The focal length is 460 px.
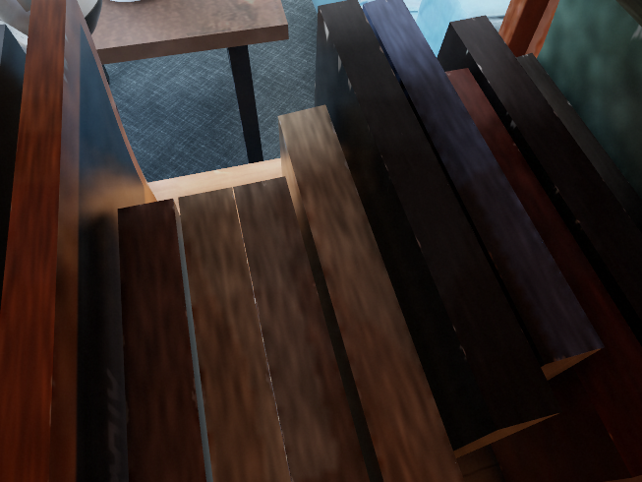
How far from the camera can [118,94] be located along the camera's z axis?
147.8 cm

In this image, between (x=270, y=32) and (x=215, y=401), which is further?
(x=270, y=32)

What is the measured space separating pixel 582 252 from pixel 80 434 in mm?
194

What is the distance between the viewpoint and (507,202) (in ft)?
0.585

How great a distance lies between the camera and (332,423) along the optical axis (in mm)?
156

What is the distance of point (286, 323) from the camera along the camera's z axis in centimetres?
17.6

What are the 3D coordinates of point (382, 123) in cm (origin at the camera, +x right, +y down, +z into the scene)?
(2.5, -4.7, 18.5)

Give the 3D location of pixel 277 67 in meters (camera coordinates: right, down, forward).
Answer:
(-0.145, -0.579, 1.557)

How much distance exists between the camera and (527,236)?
17.0 cm

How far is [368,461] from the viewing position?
0.166 metres

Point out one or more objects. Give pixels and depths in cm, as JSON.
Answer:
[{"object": "book", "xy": [283, 274], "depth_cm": 18.6}]

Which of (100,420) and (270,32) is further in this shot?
(270,32)

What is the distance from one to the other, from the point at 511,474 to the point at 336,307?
0.460 ft

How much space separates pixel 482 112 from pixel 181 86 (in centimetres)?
144.2

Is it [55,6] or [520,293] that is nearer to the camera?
[520,293]

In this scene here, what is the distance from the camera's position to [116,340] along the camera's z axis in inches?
6.68

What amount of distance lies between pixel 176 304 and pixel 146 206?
5.2 cm

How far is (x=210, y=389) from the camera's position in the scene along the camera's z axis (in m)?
0.162
